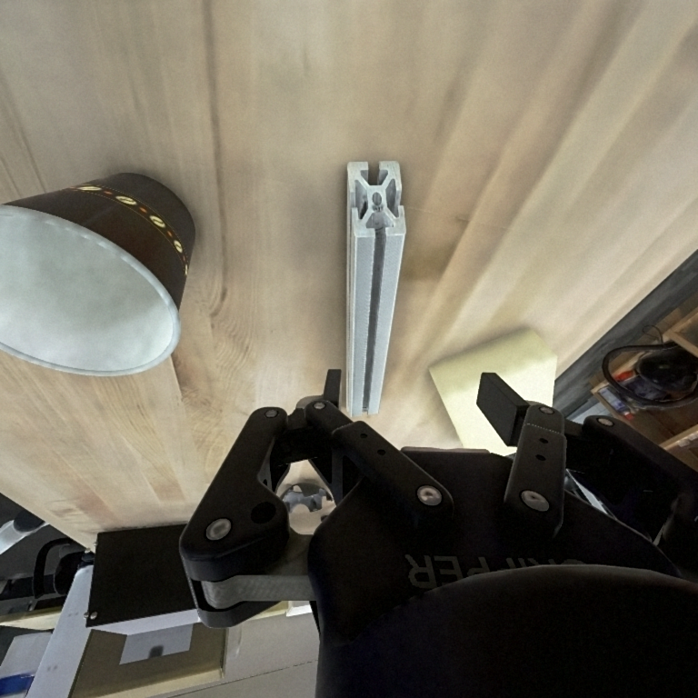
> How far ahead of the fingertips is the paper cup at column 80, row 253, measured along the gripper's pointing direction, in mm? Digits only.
30
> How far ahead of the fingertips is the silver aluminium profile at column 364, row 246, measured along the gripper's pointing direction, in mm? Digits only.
59
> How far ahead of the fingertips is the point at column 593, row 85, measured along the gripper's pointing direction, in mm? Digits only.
85
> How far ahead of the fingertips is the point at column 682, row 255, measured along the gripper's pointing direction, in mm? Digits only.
173
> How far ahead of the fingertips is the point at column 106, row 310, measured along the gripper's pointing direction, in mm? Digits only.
17
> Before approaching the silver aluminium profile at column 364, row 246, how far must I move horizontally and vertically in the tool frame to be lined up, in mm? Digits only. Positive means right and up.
-25, +75
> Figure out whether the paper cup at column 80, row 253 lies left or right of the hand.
left
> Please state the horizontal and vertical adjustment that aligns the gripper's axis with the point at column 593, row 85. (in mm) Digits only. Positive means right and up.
+126, +175
